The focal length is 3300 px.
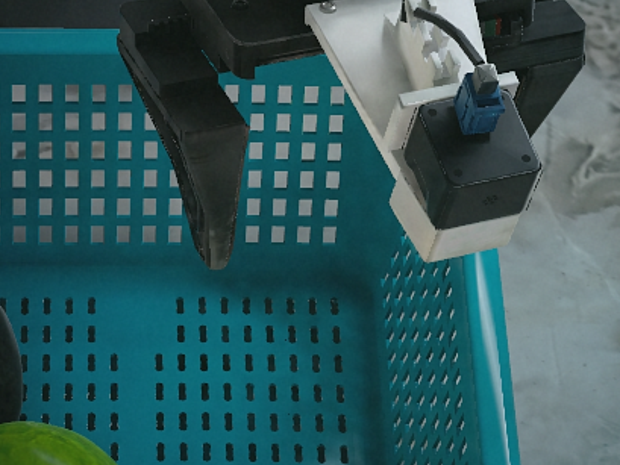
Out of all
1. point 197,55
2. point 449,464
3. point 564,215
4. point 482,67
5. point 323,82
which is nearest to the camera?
point 482,67

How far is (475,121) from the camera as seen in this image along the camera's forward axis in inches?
38.37

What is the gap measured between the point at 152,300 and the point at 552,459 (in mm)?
176

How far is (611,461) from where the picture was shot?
130.8 centimetres

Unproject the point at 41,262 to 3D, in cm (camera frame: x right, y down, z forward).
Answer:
(-11.0, 1.2, 134.8)

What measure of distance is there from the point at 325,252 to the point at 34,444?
0.630 feet

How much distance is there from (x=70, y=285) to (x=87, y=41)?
0.363 feet

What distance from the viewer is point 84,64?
1.30m

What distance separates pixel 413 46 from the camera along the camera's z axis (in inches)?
39.65

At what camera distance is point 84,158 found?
132.1 centimetres

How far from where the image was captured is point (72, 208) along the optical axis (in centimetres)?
138.2

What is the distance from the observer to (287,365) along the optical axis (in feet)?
4.35

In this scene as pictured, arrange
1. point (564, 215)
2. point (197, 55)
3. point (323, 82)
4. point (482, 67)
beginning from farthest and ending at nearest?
point (564, 215)
point (323, 82)
point (197, 55)
point (482, 67)

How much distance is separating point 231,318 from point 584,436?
151mm

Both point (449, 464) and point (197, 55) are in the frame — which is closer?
point (197, 55)

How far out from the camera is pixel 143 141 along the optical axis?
1.32 metres

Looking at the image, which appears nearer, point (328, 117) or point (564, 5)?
point (564, 5)

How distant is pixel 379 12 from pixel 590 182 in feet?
1.30

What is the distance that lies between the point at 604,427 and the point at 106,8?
29.4 centimetres

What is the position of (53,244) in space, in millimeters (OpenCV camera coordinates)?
(-104, 5, 1344)

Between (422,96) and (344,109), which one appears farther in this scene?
(344,109)

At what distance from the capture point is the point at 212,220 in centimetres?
107.0

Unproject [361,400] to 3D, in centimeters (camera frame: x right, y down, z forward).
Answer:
(2.1, 6.7, 131.7)
